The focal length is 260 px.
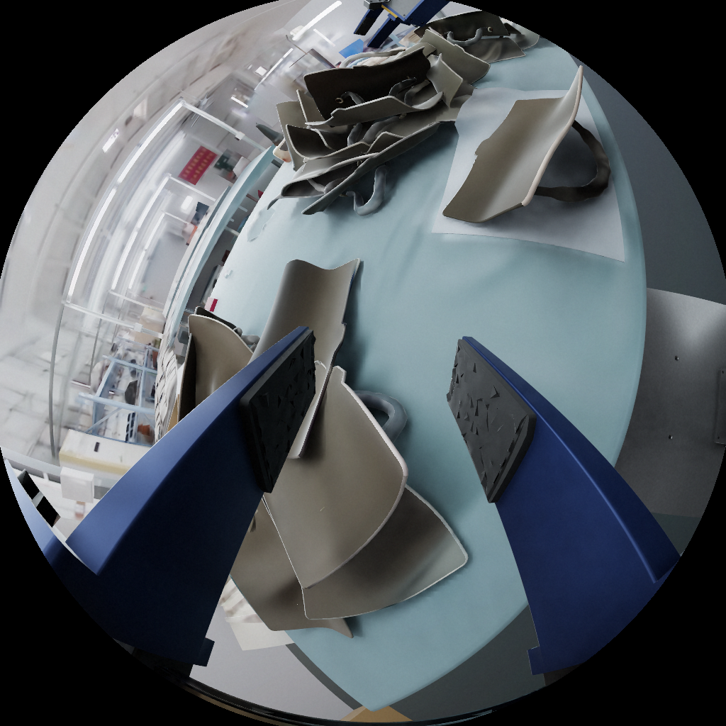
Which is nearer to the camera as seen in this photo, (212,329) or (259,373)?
(259,373)

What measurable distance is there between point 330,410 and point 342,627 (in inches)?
11.12

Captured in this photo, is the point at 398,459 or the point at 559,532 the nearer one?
the point at 559,532

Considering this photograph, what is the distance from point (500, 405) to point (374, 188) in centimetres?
39.7

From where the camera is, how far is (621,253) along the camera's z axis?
13.2cm

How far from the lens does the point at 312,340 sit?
0.086 m

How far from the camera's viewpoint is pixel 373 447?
7.13 inches

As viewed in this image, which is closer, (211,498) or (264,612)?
(211,498)

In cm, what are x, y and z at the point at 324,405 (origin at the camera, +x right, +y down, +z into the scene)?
(-3.8, 4.2, 25.1)

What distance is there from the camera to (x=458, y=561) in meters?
0.163

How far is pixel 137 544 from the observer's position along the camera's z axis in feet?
0.048

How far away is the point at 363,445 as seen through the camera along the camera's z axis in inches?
7.64

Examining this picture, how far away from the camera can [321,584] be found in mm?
203

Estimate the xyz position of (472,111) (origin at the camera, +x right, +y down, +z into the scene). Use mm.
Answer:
(182, -417, 251)

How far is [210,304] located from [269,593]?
88.6cm

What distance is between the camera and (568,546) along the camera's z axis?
0.073ft

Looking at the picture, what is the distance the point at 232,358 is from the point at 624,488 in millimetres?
480

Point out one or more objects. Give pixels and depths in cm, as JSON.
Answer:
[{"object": "taupe bag panel", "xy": [510, 188], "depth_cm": 17.6}]
